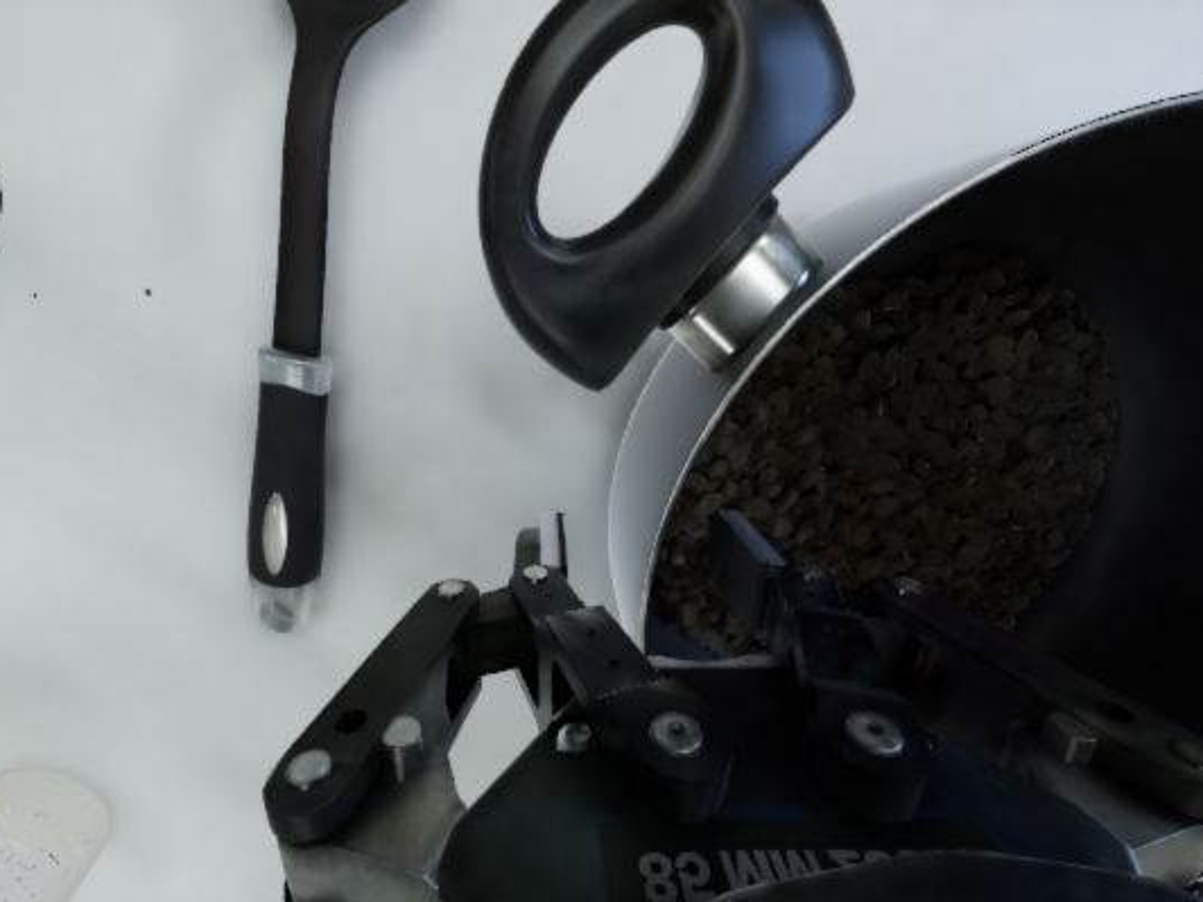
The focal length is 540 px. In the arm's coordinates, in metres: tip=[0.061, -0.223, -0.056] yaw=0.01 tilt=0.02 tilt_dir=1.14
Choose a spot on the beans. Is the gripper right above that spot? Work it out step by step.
Beans: pixel (1054, 417)
Going straight down, the gripper lands at: (616, 493)
Offset right in the image ≈ 0.183 m
Offset up in the image ≈ 0.025 m
Image right, in the arm's axes = (cos(yaw), sin(yaw)) = (cos(0.01), sin(0.01)) = (1.000, 0.010)
Image up, in the arm's axes = (-sin(yaw), cos(yaw)) = (-0.010, 1.000)
Move = offset right × image right + offset up × image up = 0.183 × (1.000, 0.010) + 0.025 × (-0.010, 1.000) = (0.183, 0.027) m
Target = tip + move = (0.061, -0.223) + (0.183, 0.027) = (0.244, -0.196) m
Length of the move = √(0.183² + 0.027²) = 0.185 m
Lined up (within 0.02 m)? 0.185 ≥ 0.02, so no
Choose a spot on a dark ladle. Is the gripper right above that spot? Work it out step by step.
Dark ladle: pixel (279, 489)
Going straight down, the gripper lands at: (616, 493)
Offset right in the image ≈ -0.127 m
Offset up in the image ≈ 0.002 m
Image right, in the arm's axes = (cos(yaw), sin(yaw)) = (cos(0.01), sin(0.01)) = (1.000, 0.010)
Image up, in the arm's axes = (-sin(yaw), cos(yaw)) = (-0.010, 1.000)
Move = offset right × image right + offset up × image up = -0.127 × (1.000, 0.010) + 0.002 × (-0.010, 1.000) = (-0.127, 0.001) m
Target = tip + move = (0.061, -0.223) + (-0.127, 0.001) = (-0.066, -0.222) m
Length of the move = √((-0.127)² + 0.001²) = 0.127 m
Lined up (within 0.02 m)? 0.127 ≥ 0.02, so no
